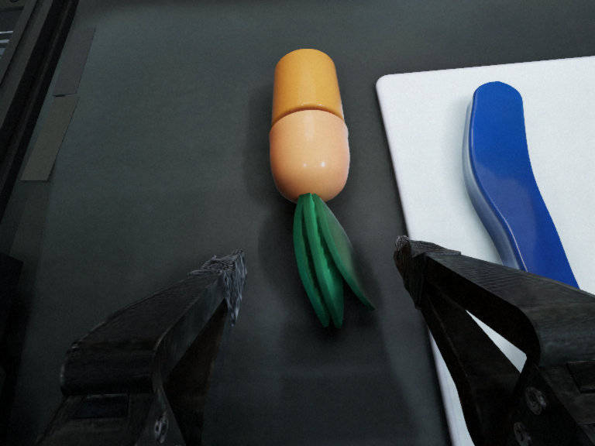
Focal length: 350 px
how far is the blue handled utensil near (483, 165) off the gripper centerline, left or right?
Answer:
Looks like 8.0 cm to the right.
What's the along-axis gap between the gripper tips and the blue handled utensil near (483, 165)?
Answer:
3.1 cm from the fingertips.
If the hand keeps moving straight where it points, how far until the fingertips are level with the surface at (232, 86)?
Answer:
I'd say 11.7 cm.
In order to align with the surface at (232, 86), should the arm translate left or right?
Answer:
The answer is left.
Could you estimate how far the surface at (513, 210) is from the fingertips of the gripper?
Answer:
It measures 8.7 cm.
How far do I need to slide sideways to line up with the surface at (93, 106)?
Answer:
From here, 13.6 cm to the left.
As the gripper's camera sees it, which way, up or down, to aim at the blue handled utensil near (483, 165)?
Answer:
Needs to go up.
